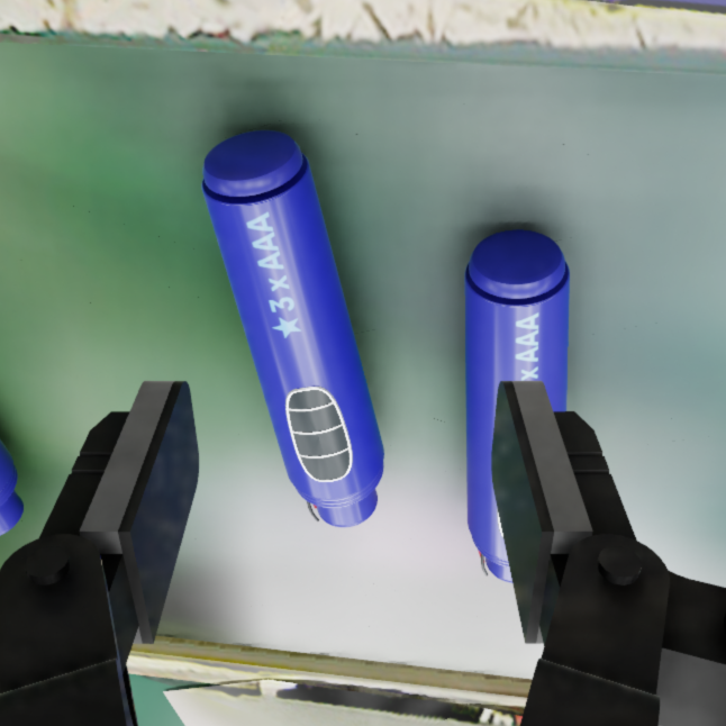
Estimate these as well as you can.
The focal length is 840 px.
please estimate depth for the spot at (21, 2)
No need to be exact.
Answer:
0.22 m
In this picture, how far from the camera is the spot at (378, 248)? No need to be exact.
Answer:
0.28 m
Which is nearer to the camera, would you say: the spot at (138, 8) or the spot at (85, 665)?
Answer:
The spot at (85, 665)
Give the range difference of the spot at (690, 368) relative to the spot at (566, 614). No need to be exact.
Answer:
0.21 m
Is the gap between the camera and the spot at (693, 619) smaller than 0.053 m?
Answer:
No
